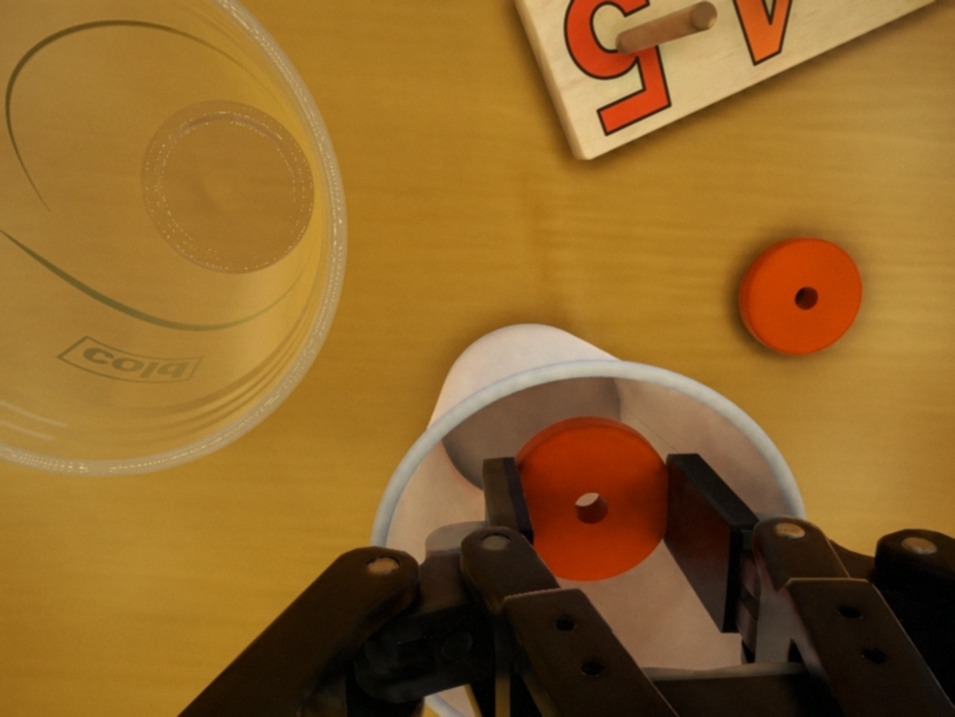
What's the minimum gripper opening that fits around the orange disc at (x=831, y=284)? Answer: 0.038 m
